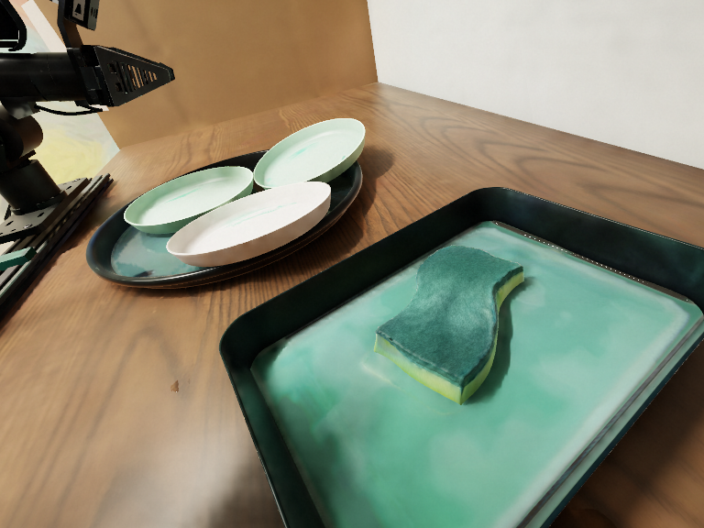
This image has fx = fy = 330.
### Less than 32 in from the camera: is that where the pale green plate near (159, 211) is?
Yes

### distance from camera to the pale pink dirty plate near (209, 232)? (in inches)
16.7 in

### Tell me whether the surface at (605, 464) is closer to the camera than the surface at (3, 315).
Yes

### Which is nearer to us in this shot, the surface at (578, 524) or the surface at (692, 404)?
The surface at (578, 524)

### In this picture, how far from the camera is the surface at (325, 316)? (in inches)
10.2 in

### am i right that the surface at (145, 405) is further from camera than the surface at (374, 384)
Yes

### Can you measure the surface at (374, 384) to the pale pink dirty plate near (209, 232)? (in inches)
12.3 in

